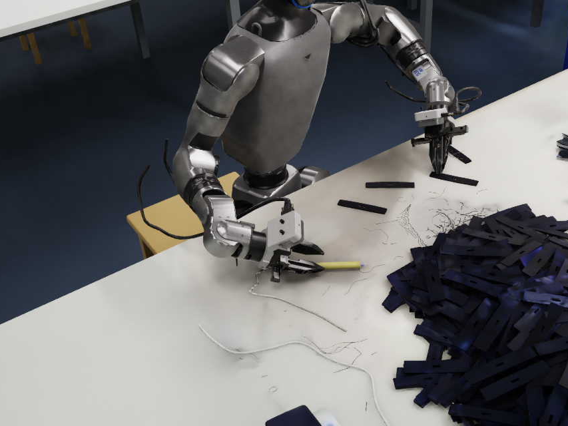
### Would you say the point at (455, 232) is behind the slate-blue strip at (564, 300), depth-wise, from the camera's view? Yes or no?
yes

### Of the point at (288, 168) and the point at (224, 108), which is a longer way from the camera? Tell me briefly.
I'd go with the point at (288, 168).

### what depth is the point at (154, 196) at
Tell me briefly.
About 279cm.

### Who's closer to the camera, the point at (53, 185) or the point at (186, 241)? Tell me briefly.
The point at (186, 241) is closer to the camera.

